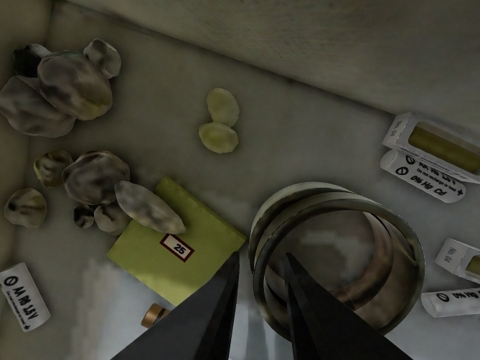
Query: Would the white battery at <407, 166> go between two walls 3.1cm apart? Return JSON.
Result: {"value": true}
